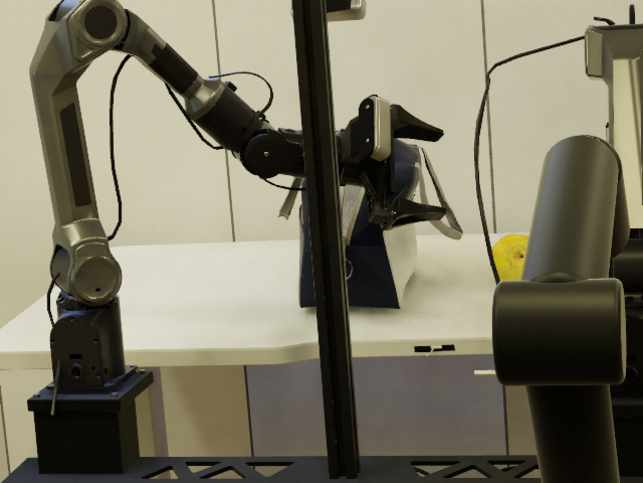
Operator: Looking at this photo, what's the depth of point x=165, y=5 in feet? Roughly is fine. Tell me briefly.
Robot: Approximately 9 ft.
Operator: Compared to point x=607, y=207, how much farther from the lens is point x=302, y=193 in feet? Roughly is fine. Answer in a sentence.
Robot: It's 4 ft farther away.
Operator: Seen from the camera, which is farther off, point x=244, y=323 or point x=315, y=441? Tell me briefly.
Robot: Farther: point x=315, y=441
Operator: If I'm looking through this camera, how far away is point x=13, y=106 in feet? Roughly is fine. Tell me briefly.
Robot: Maybe 9 ft.
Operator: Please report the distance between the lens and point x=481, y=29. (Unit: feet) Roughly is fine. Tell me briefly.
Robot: 9 ft from the camera.
